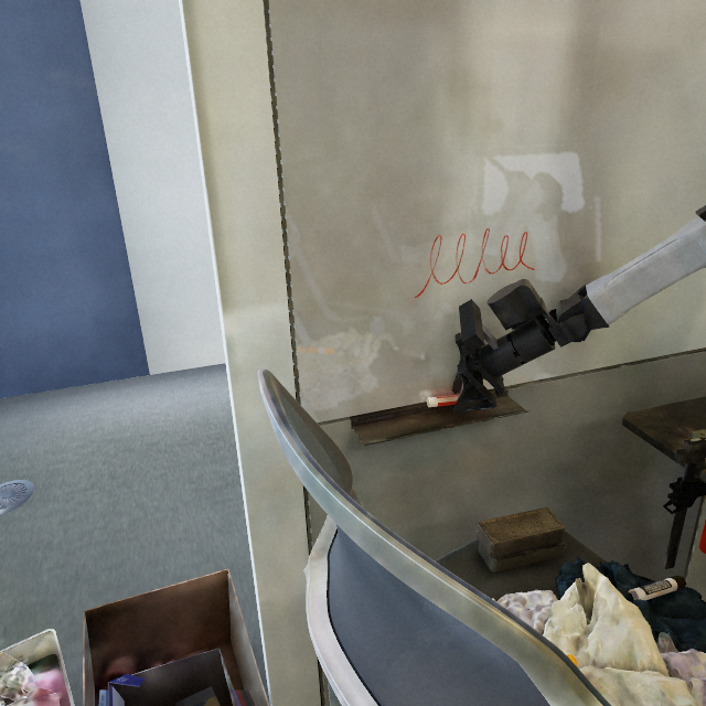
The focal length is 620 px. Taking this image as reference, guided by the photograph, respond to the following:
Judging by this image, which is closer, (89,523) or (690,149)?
(690,149)

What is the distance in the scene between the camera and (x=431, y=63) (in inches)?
35.12

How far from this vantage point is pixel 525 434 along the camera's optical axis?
1211 mm

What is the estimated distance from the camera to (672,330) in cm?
123.0

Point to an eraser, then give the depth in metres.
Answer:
[527, 527], 0.938 metres

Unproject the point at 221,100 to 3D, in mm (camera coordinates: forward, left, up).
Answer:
(825, 176, 336)

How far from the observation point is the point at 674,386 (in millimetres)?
1292

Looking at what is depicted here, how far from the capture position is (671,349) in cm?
124.8

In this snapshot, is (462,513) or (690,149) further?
(462,513)

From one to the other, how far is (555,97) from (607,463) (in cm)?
75.7

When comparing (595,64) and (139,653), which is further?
(139,653)

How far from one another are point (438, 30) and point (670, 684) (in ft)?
2.85

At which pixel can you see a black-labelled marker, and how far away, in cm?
(650, 591), 79.3 cm

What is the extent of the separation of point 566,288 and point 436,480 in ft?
1.41

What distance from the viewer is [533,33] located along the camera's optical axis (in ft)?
3.02

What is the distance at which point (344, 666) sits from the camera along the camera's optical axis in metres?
0.62

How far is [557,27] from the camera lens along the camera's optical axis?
929 mm

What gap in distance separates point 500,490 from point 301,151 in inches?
30.15

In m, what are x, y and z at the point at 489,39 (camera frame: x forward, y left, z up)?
(0.905, -0.199, 0.459)
